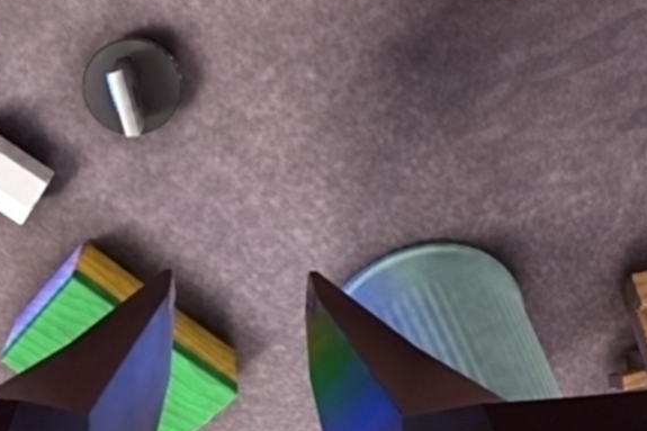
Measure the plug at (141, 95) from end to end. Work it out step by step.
True size ≈ 3.0 cm
Edges: (97, 51), (167, 121)
Size in pixels = √((167 − 97)² + (121 − 51)²) = 99 px
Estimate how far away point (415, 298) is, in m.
0.217
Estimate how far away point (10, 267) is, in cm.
23.8
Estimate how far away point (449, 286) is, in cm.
21.8
